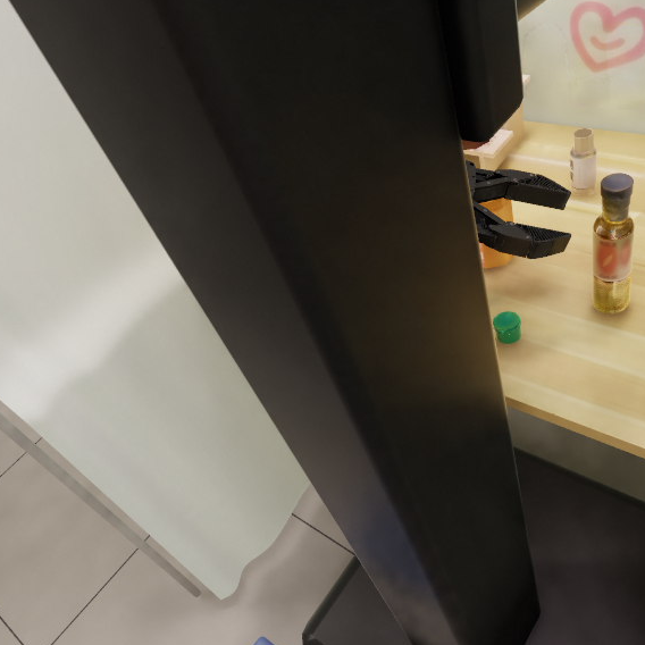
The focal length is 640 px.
depth reading for the point at (x=578, y=462) - 144.1 centimetres.
point-to-point distance the small spice shaker at pixel (x=585, y=186)–the oil bottle at pixel (x=612, y=275) - 24.9 centimetres.
the small spice shaker at pixel (x=585, y=186) depth - 93.0 centimetres.
depth to the point at (x=620, y=499) - 114.6 centimetres.
estimated depth of the oil bottle at pixel (x=612, y=275) - 73.4 centimetres.
distance the point at (x=354, y=92) to the point at (x=452, y=216) - 14.4 centimetres.
viewer distance to the point at (x=578, y=149) - 89.7 centimetres.
